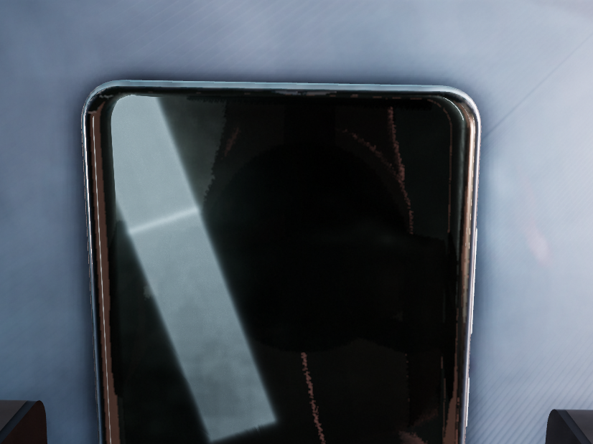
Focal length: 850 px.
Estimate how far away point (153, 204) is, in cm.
16.0
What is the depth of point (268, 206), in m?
0.161
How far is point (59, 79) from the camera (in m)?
0.163
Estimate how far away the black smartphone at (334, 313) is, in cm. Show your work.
Real size: about 7.4 cm
Edges: (91, 313), (472, 313)
Size in the image = 472 - 91 = 381 px
Depth = focal length * real size / size in the image = 850 * 7.4 / 381 = 16.5 cm
